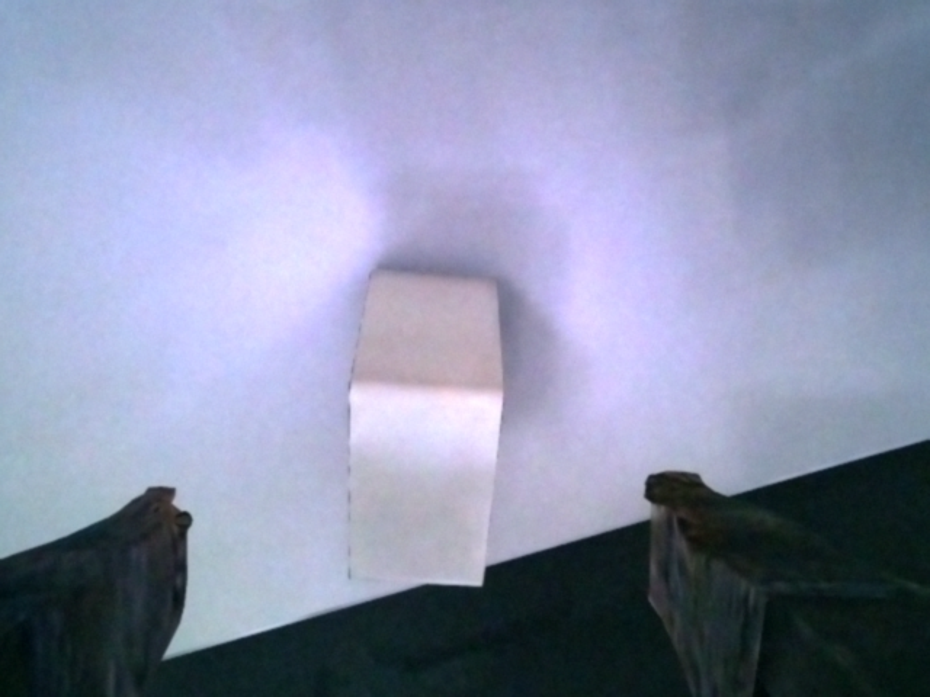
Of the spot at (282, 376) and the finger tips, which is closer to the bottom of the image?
The finger tips.
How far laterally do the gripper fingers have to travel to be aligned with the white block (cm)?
0.4 centimetres to the left.
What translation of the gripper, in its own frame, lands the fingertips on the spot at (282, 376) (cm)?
2.8 centimetres to the left, then 2.0 centimetres down, then 6.1 centimetres forward.
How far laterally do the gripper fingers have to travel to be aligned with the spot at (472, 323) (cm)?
0.7 centimetres to the right.
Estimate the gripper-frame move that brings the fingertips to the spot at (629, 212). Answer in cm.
3.3 centimetres to the right, then 1.1 centimetres up, then 6.2 centimetres forward.
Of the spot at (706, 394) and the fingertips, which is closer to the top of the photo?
The spot at (706, 394).
